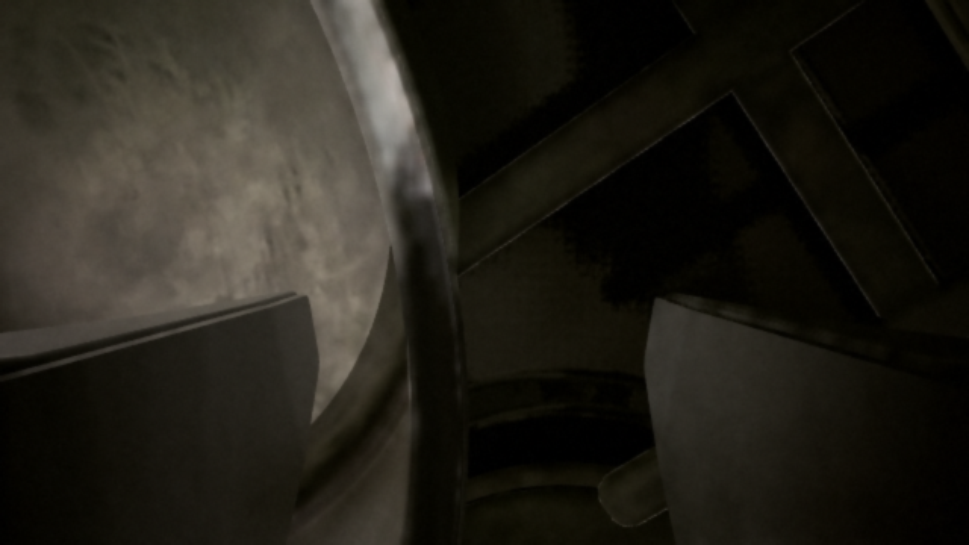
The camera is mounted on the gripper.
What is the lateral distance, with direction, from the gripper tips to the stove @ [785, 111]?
Right: 4.3 centimeters
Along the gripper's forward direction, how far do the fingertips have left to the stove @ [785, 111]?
Roughly 4.3 centimeters
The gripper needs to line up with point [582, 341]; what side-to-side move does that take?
Right: 2.2 centimeters
